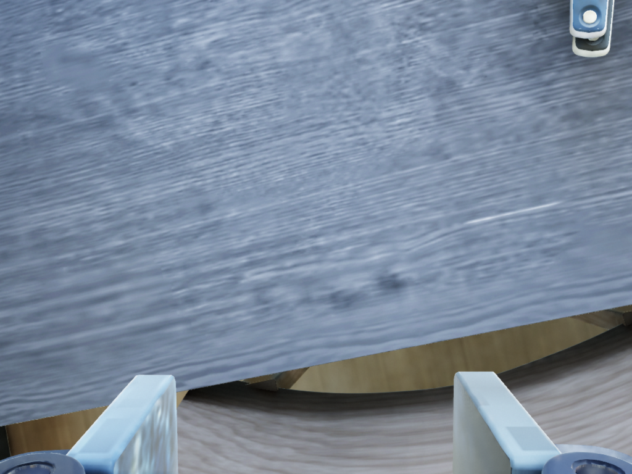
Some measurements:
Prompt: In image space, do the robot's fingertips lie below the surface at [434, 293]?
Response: yes

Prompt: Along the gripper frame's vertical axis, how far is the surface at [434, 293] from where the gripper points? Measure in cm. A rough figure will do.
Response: down: 4

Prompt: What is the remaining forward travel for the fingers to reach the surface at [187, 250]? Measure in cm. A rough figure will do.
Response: 40

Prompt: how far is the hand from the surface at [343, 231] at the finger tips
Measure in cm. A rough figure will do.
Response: 38

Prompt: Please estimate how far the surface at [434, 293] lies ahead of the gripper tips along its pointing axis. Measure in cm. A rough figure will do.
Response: 37

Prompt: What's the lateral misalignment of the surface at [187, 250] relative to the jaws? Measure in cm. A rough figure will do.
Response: left: 11

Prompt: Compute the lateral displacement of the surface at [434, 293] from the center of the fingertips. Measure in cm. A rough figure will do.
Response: right: 9

